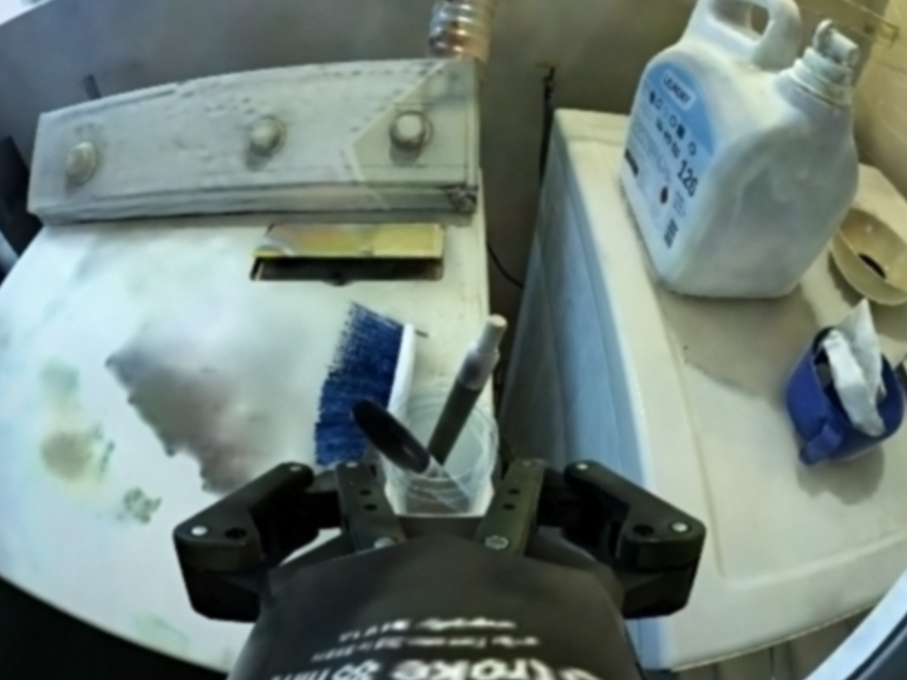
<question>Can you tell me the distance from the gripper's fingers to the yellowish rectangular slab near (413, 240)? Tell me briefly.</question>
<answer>35.1 centimetres in a straight line.</answer>
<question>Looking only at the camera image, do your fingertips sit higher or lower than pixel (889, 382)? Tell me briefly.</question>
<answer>In the camera image, the fingertips appear lower than pixel (889, 382).</answer>
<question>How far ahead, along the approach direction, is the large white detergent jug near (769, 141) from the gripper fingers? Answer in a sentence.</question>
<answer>It's 6.4 centimetres.</answer>
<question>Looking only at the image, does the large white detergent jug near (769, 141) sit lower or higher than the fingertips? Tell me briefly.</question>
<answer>The large white detergent jug near (769, 141) is higher in the image.</answer>
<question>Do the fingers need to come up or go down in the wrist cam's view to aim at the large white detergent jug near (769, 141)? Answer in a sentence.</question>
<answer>I'd say up.</answer>
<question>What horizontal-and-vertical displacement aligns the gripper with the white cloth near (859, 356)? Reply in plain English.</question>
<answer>Needs 32.2 centimetres to the right and 1.9 centimetres up to point at the white cloth near (859, 356).</answer>
